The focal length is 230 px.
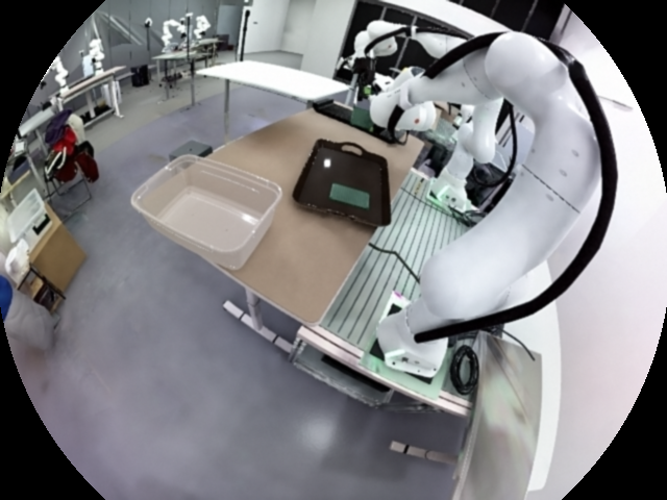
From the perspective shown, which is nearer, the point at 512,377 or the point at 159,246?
the point at 512,377

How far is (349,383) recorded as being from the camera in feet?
3.552

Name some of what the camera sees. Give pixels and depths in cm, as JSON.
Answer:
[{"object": "clear plastic box", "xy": [233, 213], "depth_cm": 55.4}, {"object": "dark brown tray", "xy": [323, 175], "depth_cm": 72.7}]

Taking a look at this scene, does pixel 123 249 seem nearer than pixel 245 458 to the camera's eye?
No

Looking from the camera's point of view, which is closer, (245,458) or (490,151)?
(490,151)

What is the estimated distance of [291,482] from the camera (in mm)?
782

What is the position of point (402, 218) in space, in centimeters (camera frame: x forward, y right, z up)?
(91.6, 28.3, 13.0)

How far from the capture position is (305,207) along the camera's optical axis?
626 mm

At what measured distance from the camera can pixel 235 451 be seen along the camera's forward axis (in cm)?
82.5

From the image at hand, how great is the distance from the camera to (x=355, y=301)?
65.2cm

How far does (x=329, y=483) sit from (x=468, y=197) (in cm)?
264.8

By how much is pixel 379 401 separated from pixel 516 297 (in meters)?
1.052

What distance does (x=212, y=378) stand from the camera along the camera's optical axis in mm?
1037

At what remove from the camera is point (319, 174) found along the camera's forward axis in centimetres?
72.5

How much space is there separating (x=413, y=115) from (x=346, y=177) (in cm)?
31.6

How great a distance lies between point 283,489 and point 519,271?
1.438m

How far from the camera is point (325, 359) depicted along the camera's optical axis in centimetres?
107.0

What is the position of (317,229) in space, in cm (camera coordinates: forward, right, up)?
(58.9, -4.1, 5.2)
